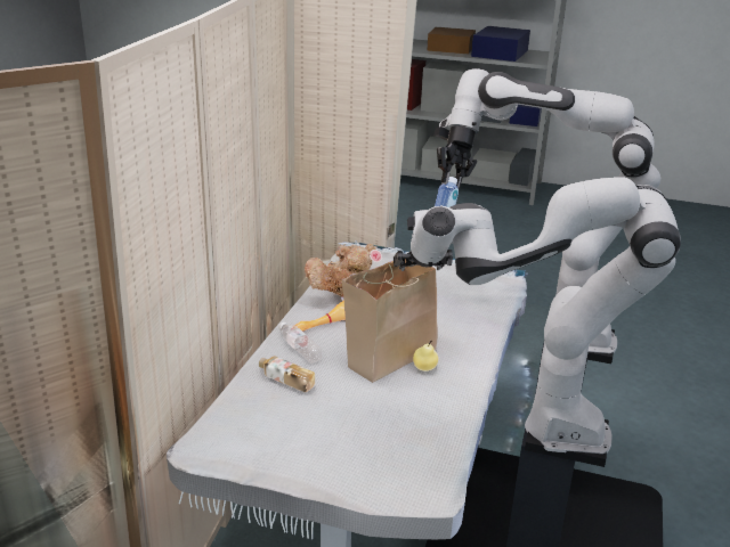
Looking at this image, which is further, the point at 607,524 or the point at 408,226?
the point at 607,524

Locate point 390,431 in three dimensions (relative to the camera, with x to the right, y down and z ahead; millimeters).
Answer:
(68, 422, 2143)

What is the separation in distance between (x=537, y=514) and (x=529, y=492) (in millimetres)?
75

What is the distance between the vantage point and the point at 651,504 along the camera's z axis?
8.982 feet

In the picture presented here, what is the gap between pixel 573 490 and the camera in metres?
2.79

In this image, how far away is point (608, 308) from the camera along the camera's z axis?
1881 mm

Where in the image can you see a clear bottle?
(313,349)

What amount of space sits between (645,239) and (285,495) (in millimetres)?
1014

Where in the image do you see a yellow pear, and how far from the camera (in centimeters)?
(429, 354), 236.0 centimeters

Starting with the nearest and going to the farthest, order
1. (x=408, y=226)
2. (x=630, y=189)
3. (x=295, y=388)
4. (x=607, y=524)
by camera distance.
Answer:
(x=630, y=189) < (x=408, y=226) < (x=295, y=388) < (x=607, y=524)

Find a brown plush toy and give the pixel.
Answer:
(338,270)

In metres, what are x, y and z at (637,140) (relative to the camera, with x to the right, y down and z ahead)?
(0.728, -0.356, 2.150)

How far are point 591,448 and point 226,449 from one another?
0.94 meters

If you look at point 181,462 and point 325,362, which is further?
point 325,362

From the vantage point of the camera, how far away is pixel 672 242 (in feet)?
5.58

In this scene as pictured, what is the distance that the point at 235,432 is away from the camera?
2.12 meters

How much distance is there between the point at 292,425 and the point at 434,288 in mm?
601

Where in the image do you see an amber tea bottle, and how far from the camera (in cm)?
(303,380), 225.7 cm

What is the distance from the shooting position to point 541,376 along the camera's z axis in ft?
6.73

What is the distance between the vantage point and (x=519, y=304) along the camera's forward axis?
2.78 meters

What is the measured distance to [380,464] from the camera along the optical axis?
6.640ft
